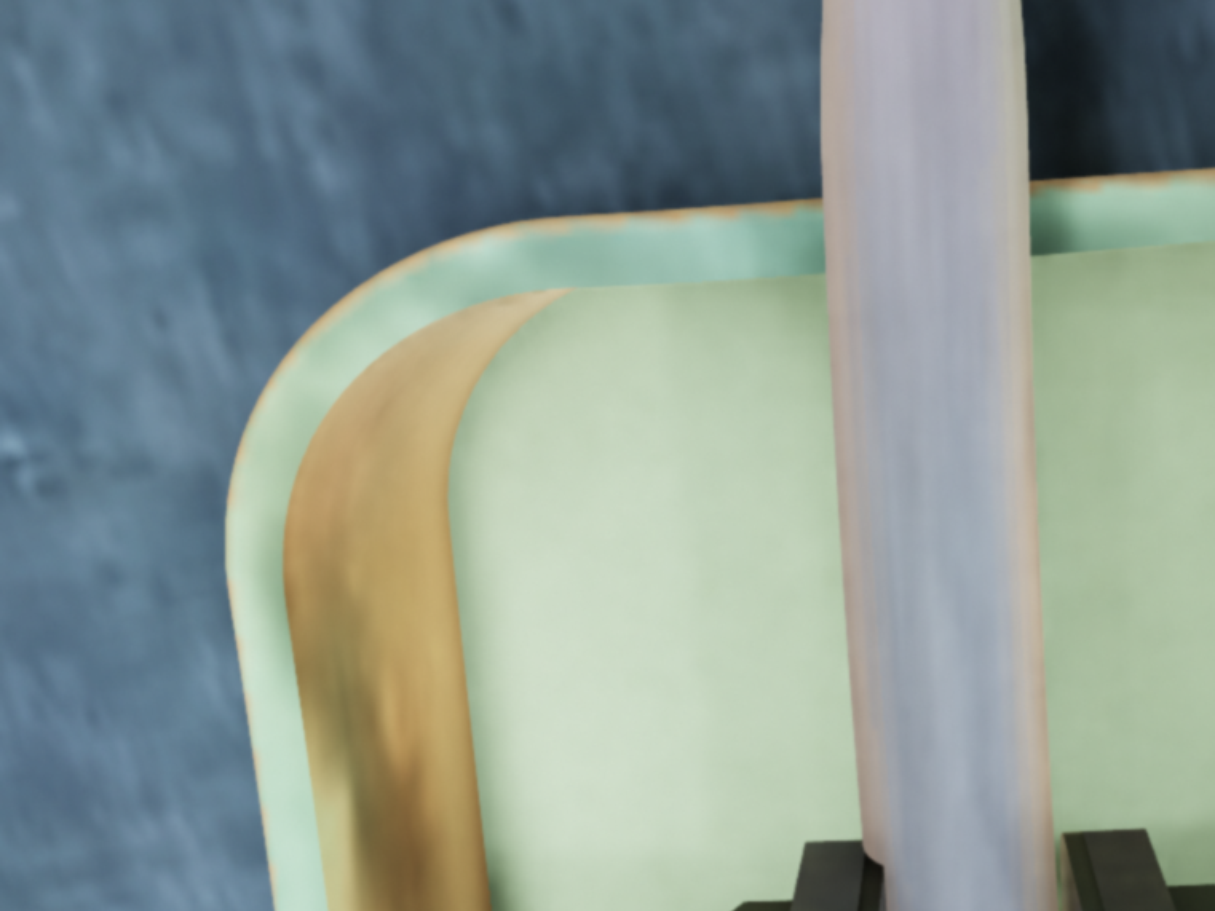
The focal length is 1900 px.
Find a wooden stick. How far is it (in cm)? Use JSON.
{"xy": [936, 720], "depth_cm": 14.2}
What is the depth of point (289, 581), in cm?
17.3
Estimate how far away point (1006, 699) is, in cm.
14.3
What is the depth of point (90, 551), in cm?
22.8
